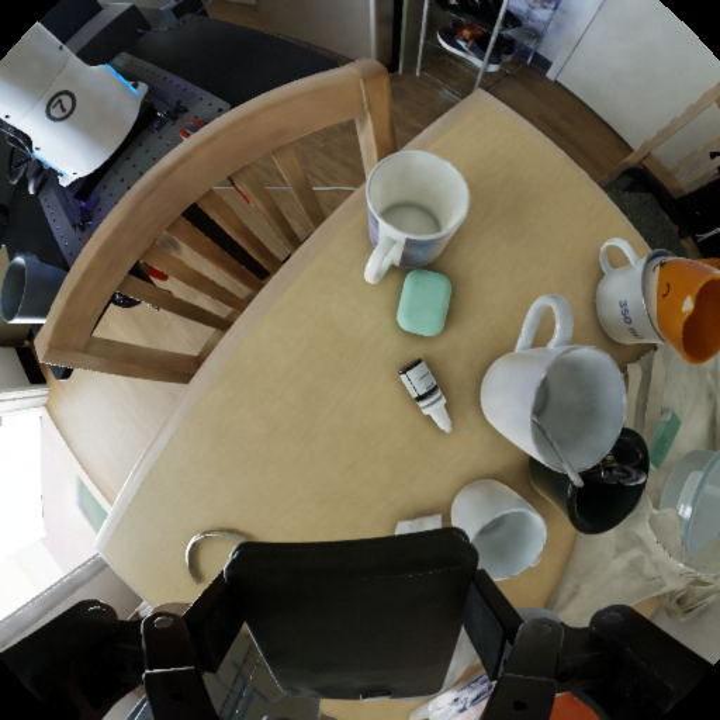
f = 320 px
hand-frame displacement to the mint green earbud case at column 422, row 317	right by 0.058 meters, up by 0.149 meters, forward by 0.161 meters
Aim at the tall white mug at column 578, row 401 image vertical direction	up
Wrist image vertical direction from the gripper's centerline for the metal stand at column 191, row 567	down
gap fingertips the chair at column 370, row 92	0.354 meters
